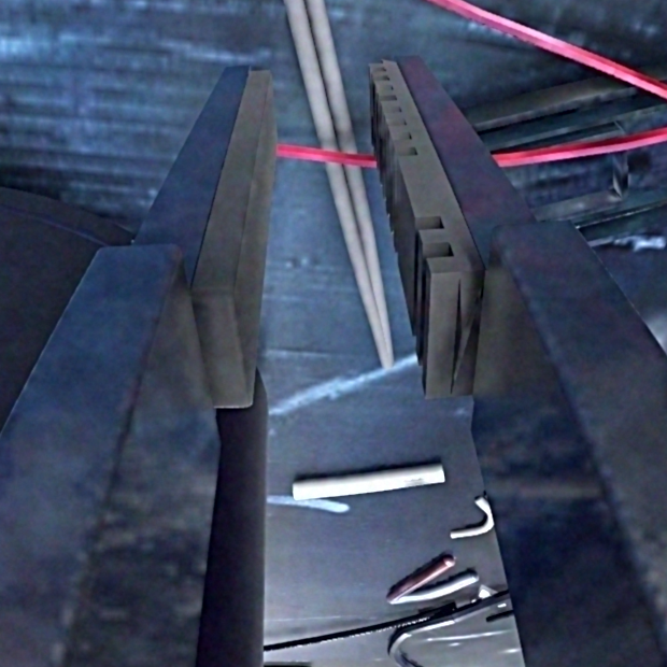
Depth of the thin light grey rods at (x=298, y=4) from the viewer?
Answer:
3.6 in.
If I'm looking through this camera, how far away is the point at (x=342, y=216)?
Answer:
4.9 in.
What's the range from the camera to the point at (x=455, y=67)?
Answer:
4.1 in.
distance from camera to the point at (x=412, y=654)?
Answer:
15.2 in.
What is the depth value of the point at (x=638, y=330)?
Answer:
1.3 in.
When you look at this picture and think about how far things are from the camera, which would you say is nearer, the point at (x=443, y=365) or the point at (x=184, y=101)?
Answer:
The point at (x=443, y=365).
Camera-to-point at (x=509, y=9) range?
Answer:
3.8 in.
